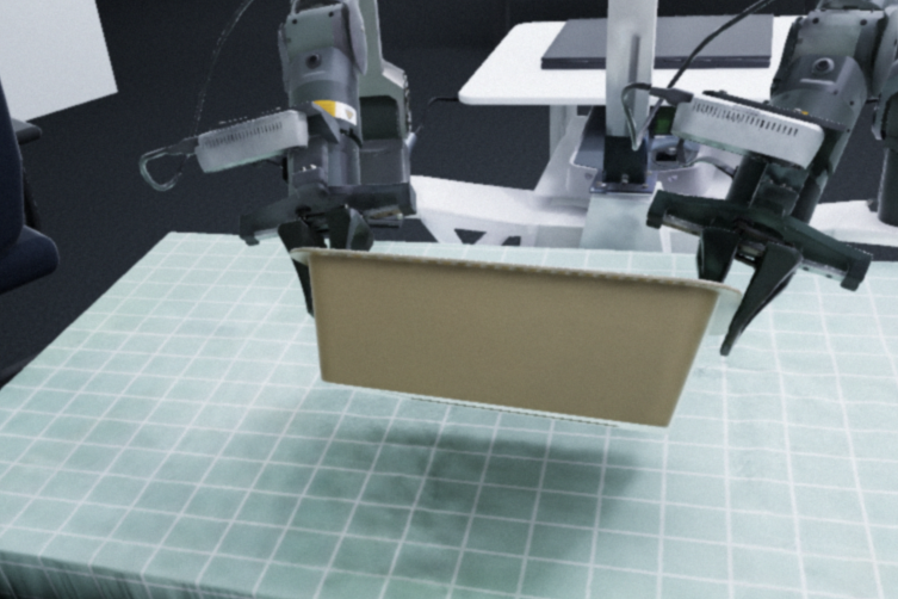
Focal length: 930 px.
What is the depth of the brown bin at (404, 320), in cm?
61.9
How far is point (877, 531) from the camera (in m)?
0.681
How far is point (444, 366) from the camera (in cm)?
63.6
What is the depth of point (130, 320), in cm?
107.0
